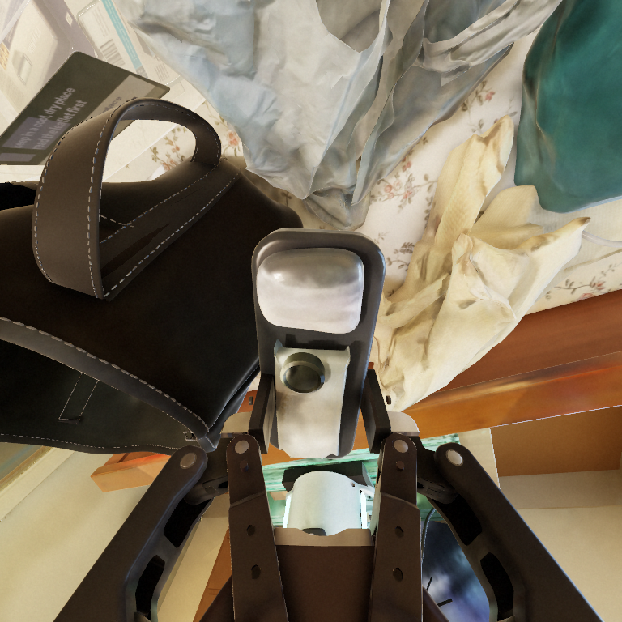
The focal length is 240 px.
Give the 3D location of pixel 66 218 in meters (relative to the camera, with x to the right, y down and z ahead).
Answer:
(-0.104, -0.039, 0.104)

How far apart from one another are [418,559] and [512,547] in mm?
29

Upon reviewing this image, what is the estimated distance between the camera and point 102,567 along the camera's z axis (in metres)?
0.07

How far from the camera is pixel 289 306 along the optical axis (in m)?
0.10

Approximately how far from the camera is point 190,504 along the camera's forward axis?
98 mm

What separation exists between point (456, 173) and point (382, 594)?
34.1 centimetres

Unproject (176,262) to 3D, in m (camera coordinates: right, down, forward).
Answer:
(-0.091, -0.033, 0.166)

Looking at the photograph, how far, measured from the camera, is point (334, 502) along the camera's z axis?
0.42 m

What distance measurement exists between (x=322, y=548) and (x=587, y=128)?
308 mm

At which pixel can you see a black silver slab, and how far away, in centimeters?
[312, 288], 9.1 centimeters

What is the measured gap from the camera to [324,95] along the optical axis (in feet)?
0.48

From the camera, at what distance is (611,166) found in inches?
7.23

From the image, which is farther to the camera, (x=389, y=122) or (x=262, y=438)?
(x=389, y=122)

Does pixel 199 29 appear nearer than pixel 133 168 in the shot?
Yes

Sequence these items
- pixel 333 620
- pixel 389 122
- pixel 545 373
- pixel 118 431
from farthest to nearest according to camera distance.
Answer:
1. pixel 118 431
2. pixel 545 373
3. pixel 389 122
4. pixel 333 620

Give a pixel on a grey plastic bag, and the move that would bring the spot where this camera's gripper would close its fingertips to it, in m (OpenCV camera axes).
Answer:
(415,98), offset (0.097, -0.241, 0.090)

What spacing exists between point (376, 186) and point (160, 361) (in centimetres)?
32.6

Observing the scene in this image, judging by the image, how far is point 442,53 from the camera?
0.17 metres

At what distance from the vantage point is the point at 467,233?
25.0 centimetres
